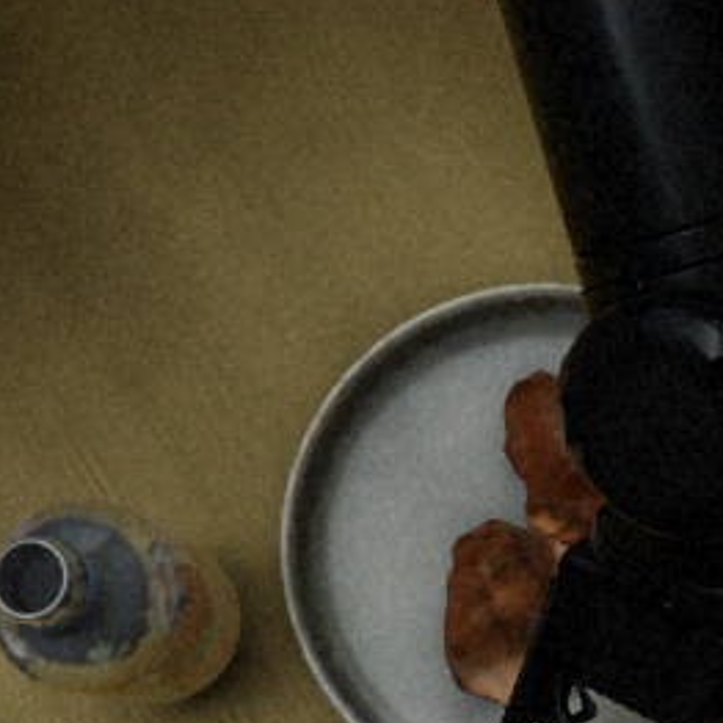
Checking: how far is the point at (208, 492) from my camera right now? 0.717 m.
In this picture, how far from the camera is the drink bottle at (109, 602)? 0.548 m.
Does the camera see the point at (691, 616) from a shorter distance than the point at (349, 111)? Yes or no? Yes.
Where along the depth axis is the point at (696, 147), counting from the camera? 0.477 m.
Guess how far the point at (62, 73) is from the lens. 0.766 m.
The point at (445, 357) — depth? 0.712 m.
